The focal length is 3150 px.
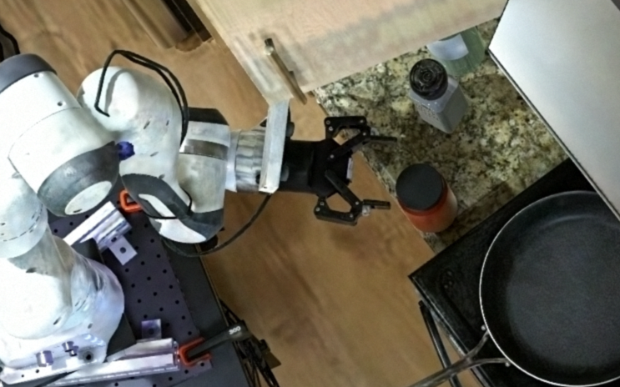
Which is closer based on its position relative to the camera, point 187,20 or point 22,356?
point 22,356

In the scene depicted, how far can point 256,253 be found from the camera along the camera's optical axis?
544.3 cm

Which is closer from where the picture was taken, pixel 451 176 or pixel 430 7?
pixel 430 7

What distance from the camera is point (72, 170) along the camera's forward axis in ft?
12.744

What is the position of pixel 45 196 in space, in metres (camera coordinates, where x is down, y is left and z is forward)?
(0.004, 0.328, 3.905)

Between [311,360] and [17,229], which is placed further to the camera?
[311,360]

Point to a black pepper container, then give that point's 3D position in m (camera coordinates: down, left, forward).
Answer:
(437,113), at (-0.111, -0.177, 4.362)

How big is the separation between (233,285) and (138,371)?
912mm

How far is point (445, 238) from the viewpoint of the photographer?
4424 mm

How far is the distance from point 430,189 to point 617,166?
2.699ft

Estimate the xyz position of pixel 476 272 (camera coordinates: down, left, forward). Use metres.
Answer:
(0.109, -0.230, 4.354)

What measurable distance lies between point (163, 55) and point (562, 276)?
1.443 metres

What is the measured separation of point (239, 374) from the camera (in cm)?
454.5

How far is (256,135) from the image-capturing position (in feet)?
14.312

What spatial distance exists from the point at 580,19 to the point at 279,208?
77.31 inches

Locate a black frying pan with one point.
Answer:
[547,301]

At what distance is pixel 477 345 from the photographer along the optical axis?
14.000 ft

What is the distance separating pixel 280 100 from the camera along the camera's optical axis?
3892mm

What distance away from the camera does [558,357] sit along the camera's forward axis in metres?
4.284
